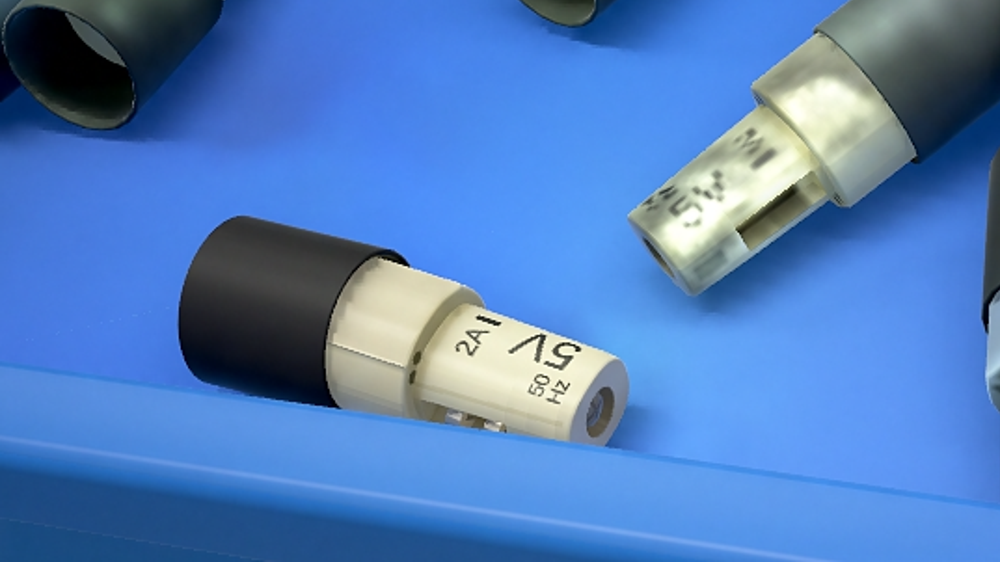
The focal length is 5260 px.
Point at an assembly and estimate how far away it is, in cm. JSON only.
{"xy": [872, 107], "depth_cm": 66.1}
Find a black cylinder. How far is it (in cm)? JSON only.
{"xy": [250, 283], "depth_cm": 66.3}
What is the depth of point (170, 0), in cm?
72.3
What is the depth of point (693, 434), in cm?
65.3
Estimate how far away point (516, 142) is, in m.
0.702
